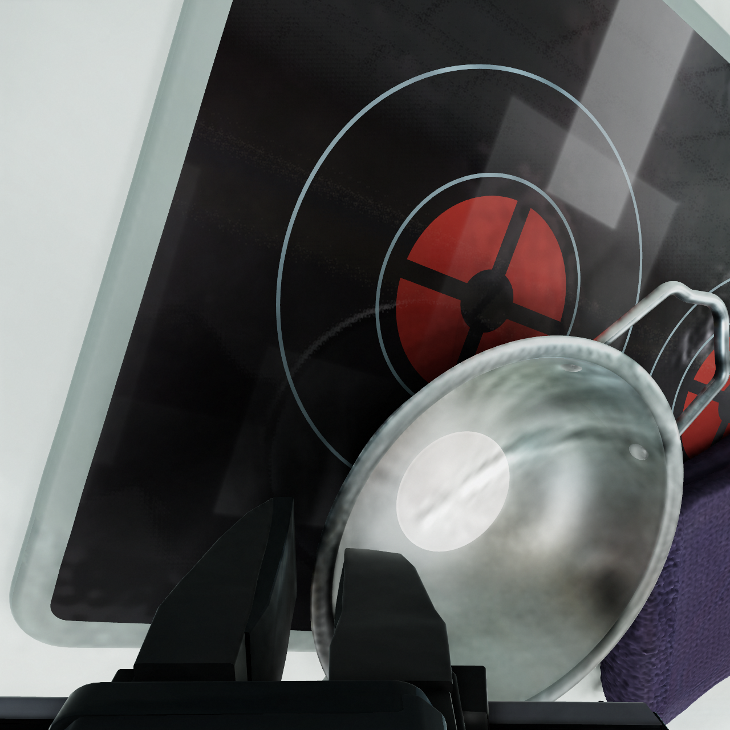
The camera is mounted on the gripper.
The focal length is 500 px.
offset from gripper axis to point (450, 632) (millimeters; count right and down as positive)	[33, 37]
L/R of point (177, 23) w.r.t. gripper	left
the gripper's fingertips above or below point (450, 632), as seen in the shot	above
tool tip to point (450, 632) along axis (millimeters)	18
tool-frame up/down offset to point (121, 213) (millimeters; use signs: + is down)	-72
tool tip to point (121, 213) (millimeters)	81
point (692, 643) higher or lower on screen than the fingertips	lower
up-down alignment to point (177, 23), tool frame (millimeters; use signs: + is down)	-105
